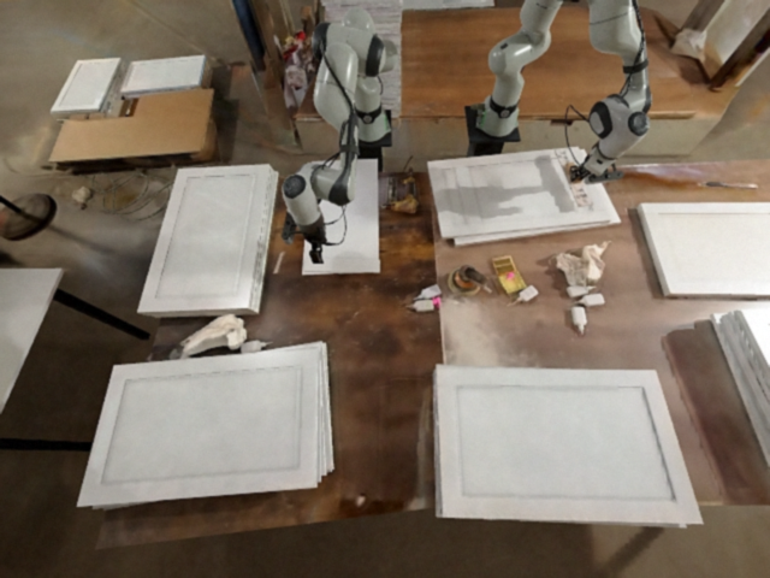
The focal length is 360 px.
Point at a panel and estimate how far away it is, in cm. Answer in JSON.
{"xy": [211, 264], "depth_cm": 131.6}
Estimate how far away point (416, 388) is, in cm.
117.0
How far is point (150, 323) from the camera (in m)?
2.23
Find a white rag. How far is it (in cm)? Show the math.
Position in the image: (218, 332)
Edge pixels: (187, 337), (245, 330)
Size in pixels = sqrt((245 - 187)^2 + (337 - 330)^2) = 58 px
Actual size: about 19.1 cm
Distance = focal length * actual size / size in pixels = 360 * 19.1 / 58 = 118.6 cm
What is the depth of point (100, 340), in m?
2.19
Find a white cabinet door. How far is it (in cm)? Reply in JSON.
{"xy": [523, 175], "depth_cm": 149.6}
